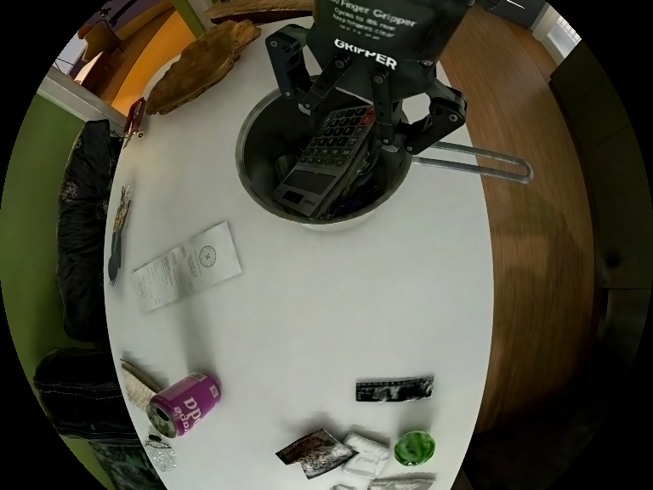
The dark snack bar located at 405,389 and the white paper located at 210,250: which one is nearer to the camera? the dark snack bar
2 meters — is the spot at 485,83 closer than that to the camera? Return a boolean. true
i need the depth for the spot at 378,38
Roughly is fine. 0.06 meters
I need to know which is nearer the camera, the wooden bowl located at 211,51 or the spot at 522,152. the wooden bowl located at 211,51
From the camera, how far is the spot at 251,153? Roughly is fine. 0.23 meters
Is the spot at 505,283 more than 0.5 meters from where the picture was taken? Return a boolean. true
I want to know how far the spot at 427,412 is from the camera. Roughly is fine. 0.25 meters
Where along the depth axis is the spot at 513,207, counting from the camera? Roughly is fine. 0.95 meters
